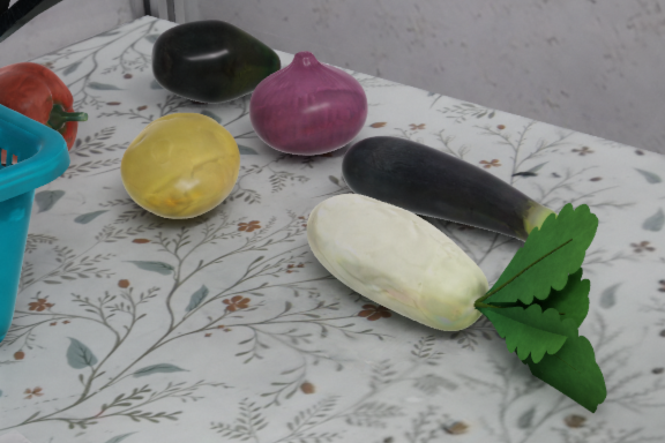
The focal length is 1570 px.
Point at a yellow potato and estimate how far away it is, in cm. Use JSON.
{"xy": [208, 160], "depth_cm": 91.3}
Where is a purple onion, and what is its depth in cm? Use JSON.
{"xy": [311, 109], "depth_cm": 97.8}
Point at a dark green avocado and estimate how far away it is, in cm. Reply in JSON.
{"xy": [236, 65], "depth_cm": 107.4}
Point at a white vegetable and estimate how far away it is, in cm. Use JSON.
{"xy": [366, 230], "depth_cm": 82.4}
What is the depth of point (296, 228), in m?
0.925
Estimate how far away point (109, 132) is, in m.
1.061
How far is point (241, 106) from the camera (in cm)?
109.5
